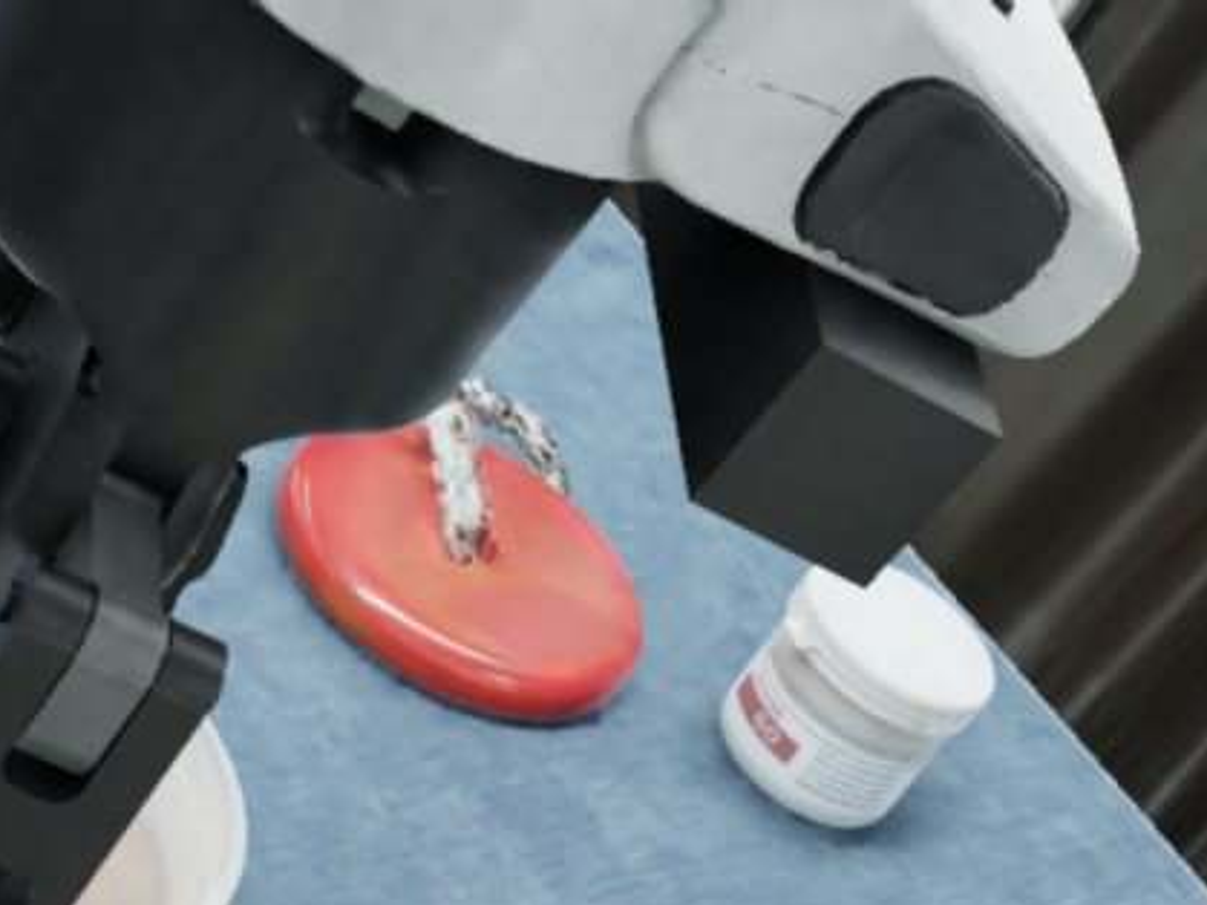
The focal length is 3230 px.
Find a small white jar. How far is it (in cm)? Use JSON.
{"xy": [831, 733], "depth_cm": 76.6}
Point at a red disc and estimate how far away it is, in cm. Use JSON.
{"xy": [551, 606], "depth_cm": 77.5}
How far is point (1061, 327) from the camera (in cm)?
36.7
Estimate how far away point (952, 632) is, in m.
0.782
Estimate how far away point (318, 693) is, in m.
0.733
